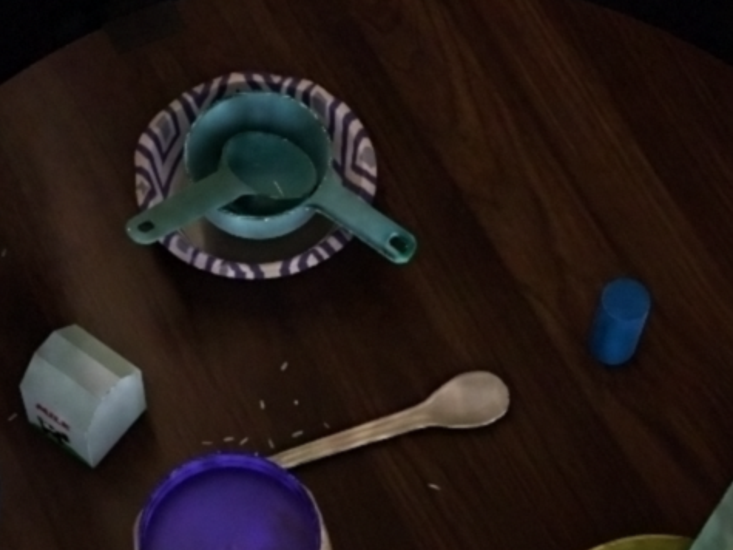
### Which of these two is further from the camera: the spot at (x=136, y=16), the purple lid at (x=244, y=510)?
(a) the purple lid at (x=244, y=510)
(b) the spot at (x=136, y=16)
(b)

### Quick one: depth of the teal measuring cup at (x=275, y=173)?
(a) 1.35 metres
(b) 2.76 metres
(c) 5.66 metres
(d) 11.61 metres
(a)

### i need the depth for the wooden spoon at (x=439, y=410)
(a) 0.72 metres
(b) 1.28 metres
(b)

### Please report the distance between the lens and the spot at (x=724, y=263).
(a) 1.34 metres
(b) 2.16 metres
(a)

